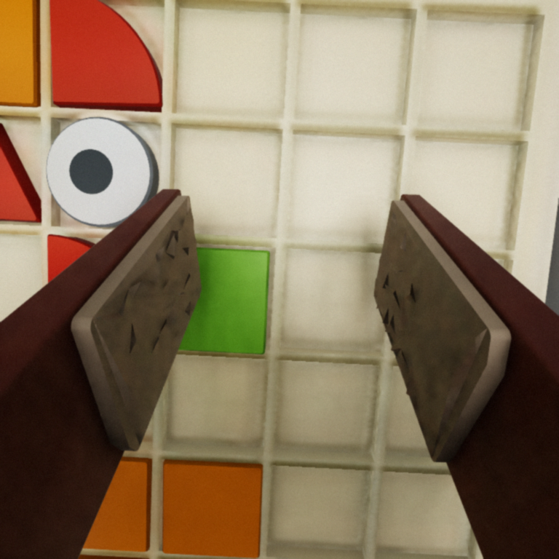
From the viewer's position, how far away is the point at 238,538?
9.0cm

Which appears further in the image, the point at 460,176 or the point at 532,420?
the point at 460,176

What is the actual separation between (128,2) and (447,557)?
0.543ft

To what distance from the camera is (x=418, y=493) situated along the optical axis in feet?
0.306

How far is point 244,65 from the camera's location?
84 mm

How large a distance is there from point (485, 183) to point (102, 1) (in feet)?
0.339

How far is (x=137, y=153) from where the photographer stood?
81mm

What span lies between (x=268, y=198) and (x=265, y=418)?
0.058 metres

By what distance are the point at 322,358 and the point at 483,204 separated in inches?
2.21

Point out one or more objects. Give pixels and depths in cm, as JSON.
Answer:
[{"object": "orange square tile", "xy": [202, 495], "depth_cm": 8.9}, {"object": "white eye tile", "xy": [124, 175], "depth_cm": 8.2}]

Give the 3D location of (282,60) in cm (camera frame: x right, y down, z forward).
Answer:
(0.1, -5.3, 8.3)

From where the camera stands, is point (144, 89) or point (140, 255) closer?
point (140, 255)

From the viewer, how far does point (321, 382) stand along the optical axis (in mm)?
91

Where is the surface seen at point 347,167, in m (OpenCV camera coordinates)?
(0.017, -0.028, 0.086)

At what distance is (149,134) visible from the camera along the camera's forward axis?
8.6 centimetres

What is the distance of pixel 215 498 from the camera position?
0.089 meters

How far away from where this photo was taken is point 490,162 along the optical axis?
0.278 ft
